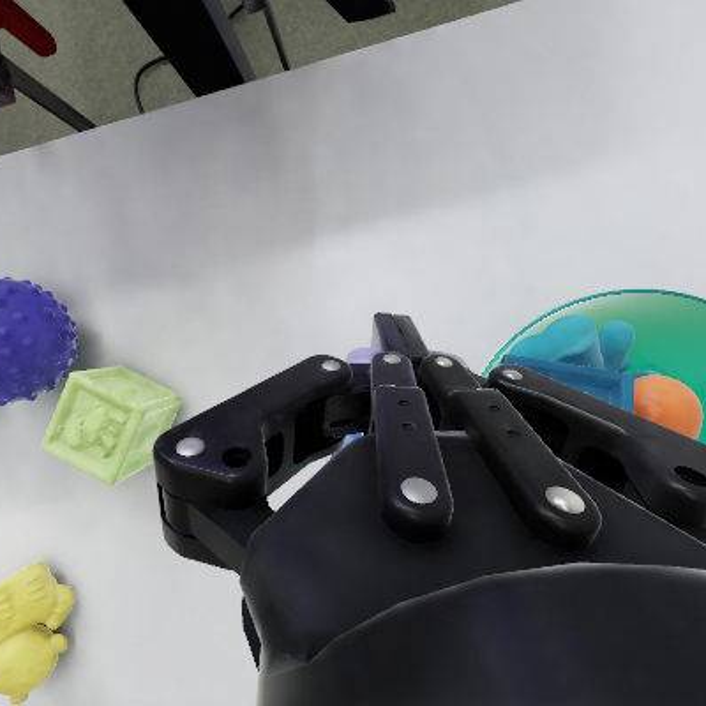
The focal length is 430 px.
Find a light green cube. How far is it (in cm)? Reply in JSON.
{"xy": [87, 419], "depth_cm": 27.1}
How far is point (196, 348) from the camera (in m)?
0.313
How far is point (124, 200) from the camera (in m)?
0.315
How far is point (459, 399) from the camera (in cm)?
10.2
